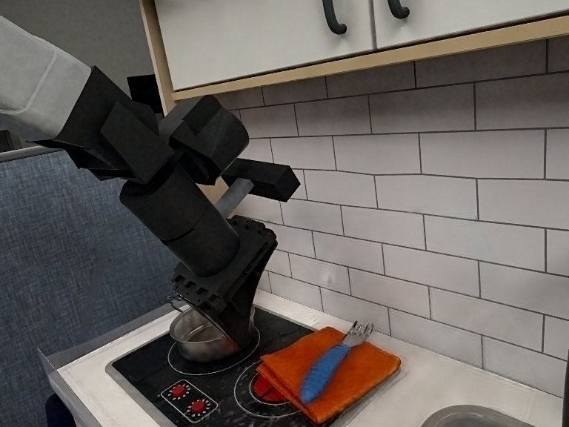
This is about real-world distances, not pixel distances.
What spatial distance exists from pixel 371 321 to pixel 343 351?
81mm

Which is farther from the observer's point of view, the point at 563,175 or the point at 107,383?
the point at 107,383

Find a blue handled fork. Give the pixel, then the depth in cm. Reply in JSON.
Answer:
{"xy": [335, 353], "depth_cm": 41.4}

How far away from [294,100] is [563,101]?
0.258 m

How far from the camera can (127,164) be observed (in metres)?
0.306

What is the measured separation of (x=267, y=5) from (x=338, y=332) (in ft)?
1.102

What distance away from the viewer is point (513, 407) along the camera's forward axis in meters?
0.355

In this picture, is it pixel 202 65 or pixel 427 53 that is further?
pixel 202 65

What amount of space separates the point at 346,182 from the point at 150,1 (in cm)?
31.3

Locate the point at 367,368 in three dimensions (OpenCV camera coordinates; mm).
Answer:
(80, 148, 411)

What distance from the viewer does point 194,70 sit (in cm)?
48.2

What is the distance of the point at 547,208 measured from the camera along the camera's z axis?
1.052 ft

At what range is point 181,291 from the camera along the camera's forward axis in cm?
41.4

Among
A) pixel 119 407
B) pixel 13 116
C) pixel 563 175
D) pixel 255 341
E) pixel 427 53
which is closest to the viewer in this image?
pixel 13 116

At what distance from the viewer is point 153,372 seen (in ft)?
1.542

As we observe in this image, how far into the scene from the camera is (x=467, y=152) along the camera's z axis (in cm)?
35.1

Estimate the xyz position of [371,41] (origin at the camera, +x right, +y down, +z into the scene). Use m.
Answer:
(0.063, -0.125, 0.314)

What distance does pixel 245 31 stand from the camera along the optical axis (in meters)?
0.404
